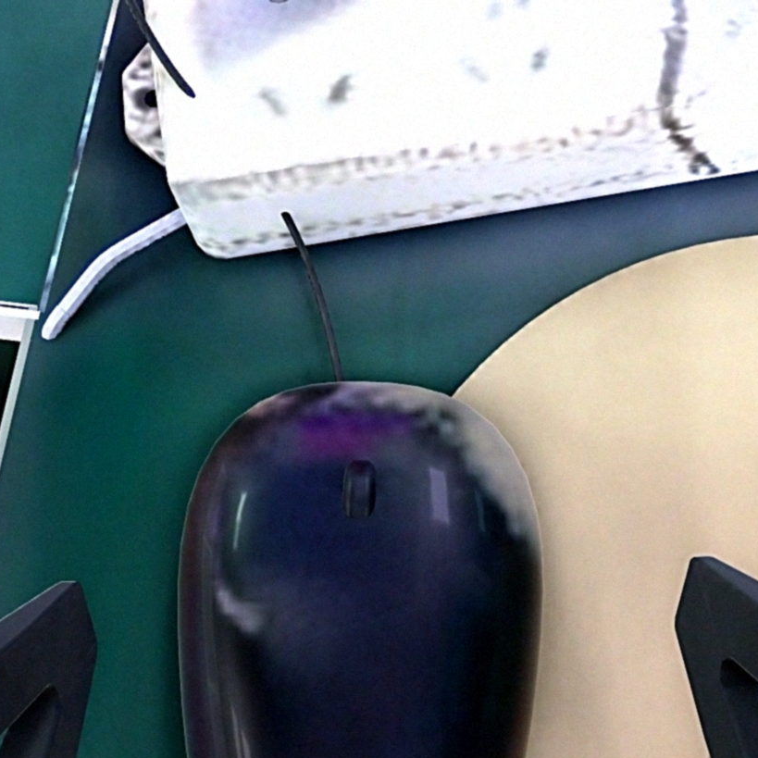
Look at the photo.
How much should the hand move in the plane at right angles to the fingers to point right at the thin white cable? 0.052 m to the left, 0.030 m up.
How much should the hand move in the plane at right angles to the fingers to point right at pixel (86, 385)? 0.064 m to the left, 0.003 m up.
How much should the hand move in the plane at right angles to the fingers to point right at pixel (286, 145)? 0.017 m to the left, 0.052 m up.
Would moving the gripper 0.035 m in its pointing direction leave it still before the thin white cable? Yep.
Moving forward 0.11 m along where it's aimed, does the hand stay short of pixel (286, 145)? Nope.
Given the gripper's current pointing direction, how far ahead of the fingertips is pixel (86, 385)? Approximately 0.068 m.
